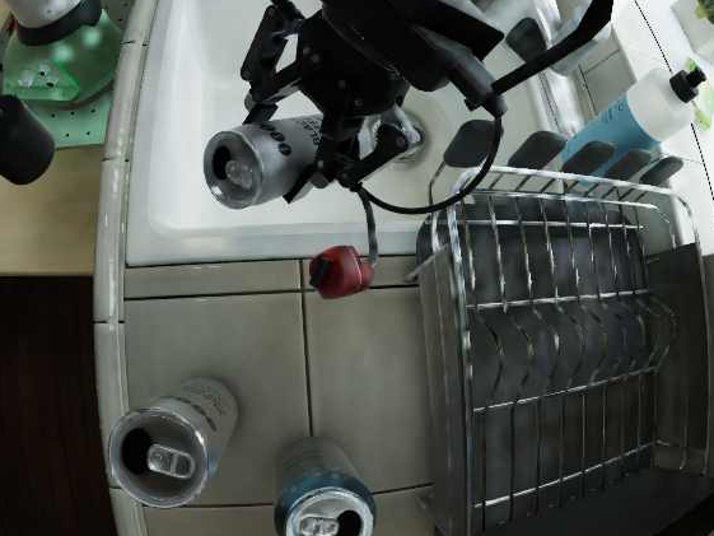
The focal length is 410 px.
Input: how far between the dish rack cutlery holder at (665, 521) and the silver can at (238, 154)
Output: About 44.1 cm.
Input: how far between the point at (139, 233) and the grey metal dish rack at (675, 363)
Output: About 56.4 cm.
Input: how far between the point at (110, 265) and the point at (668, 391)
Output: About 58.9 cm.
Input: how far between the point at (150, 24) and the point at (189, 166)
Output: About 18.3 cm.
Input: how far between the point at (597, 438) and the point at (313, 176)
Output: About 39.9 cm.
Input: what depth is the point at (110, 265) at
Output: Somewhere near 31.3 cm.
